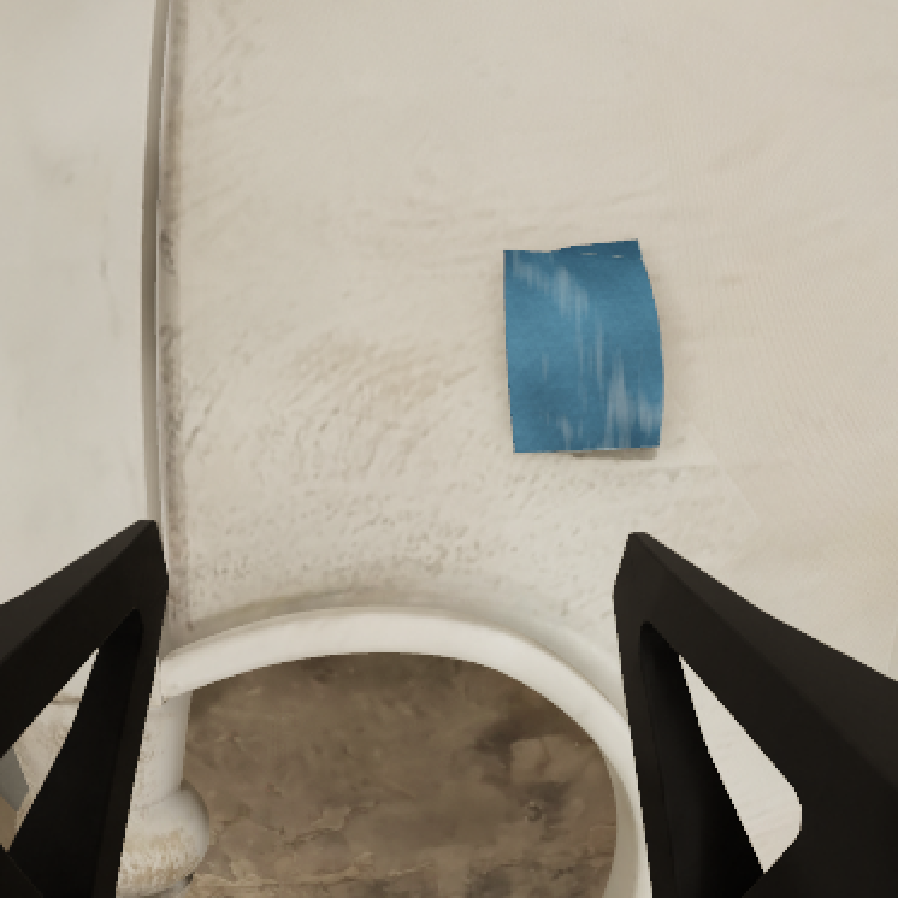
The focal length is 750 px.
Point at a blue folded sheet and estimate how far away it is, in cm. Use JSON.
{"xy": [579, 318], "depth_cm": 24.9}
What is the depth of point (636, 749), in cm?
10.3
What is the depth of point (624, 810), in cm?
25.7
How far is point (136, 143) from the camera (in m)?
0.242
